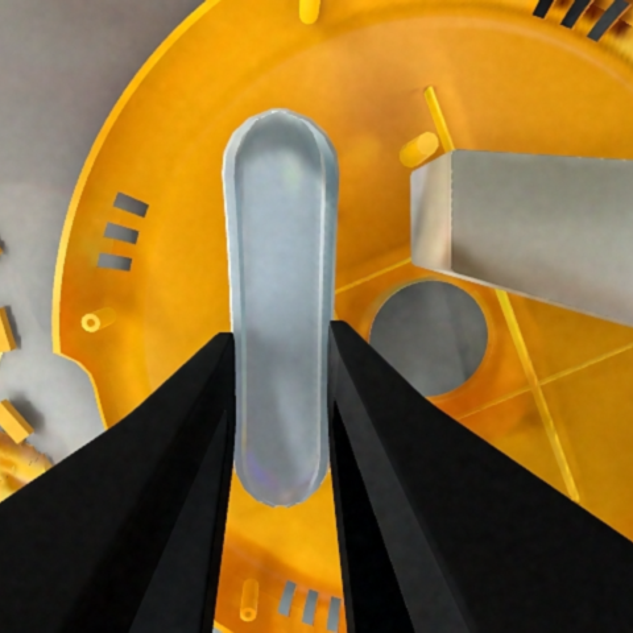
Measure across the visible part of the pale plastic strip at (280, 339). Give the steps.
True size ~ 7.3 cm
Endpoints: (280, 108), (280, 506)
Size in pixels = 506 - 108 = 398 px
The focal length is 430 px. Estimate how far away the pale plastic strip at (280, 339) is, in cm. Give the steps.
Depth = focal length * true size / size in pixels = 430 * 7.3 / 398 = 7.9 cm
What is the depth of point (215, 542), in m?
0.067
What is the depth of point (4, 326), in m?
0.117
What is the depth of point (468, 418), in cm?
12.4
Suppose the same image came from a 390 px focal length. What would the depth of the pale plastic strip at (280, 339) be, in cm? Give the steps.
Depth = focal length * true size / size in pixels = 390 * 7.3 / 398 = 7.2 cm
